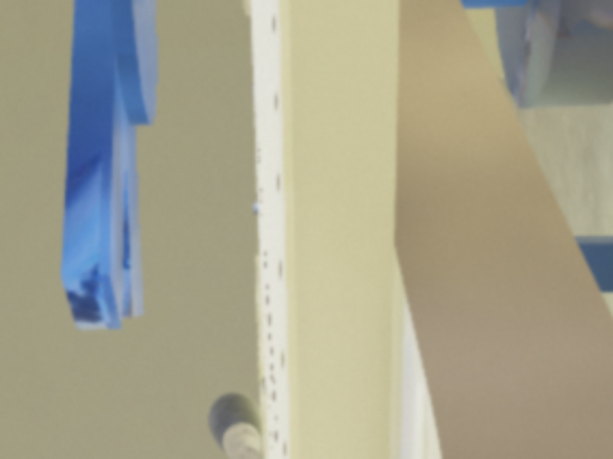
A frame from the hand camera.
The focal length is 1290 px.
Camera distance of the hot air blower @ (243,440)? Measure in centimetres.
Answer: 141.0
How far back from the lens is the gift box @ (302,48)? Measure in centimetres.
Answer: 12.3
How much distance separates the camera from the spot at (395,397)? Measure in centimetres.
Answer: 14.8
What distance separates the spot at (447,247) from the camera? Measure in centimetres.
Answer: 14.3
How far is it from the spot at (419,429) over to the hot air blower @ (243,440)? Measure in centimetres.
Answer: 130.3
